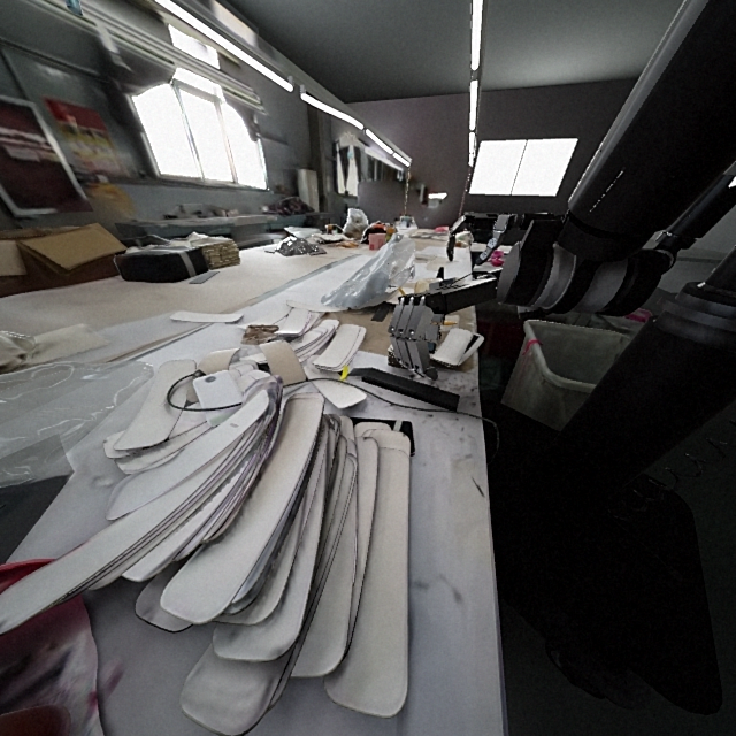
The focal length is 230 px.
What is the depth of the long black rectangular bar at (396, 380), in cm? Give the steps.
True size: about 22.4 cm
Edges: (352, 369), (438, 392)
Apparent size = sqrt((438 - 352)^2 + (392 - 369)^2) = 89 px
Depth = focal length * true size / apparent size = 230 * 22.4 / 89 = 57.9 cm
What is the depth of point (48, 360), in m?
0.61
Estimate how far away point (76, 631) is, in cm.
23.3
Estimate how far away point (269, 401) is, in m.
0.37
